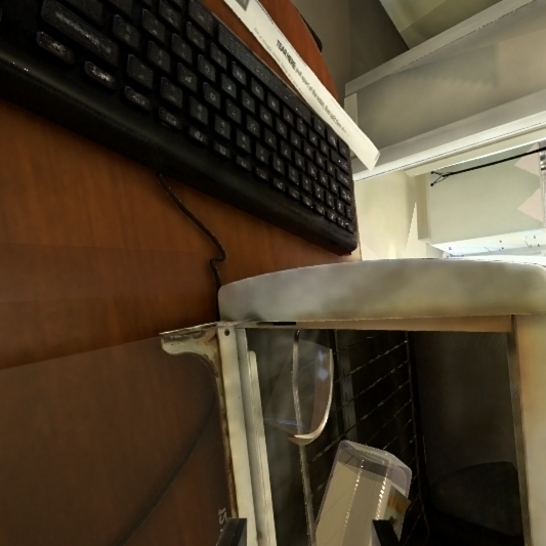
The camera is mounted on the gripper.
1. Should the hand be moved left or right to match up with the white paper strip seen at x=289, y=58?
Left!
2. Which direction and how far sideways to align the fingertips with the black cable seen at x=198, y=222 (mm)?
Estimate: 76 mm to the left.
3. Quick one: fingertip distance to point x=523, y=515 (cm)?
16.8 cm.
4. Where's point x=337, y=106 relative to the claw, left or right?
Right!
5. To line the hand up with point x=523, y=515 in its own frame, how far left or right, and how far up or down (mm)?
It's 138 mm to the right and 38 mm down in the gripper's frame.
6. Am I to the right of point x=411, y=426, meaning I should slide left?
No.
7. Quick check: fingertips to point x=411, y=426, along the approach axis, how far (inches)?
9.5 in.
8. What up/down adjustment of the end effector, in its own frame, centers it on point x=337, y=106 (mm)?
The up/down offset of point x=337, y=106 from the tool axis, in the tool frame, is 335 mm up.
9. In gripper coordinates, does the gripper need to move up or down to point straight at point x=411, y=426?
It's down.
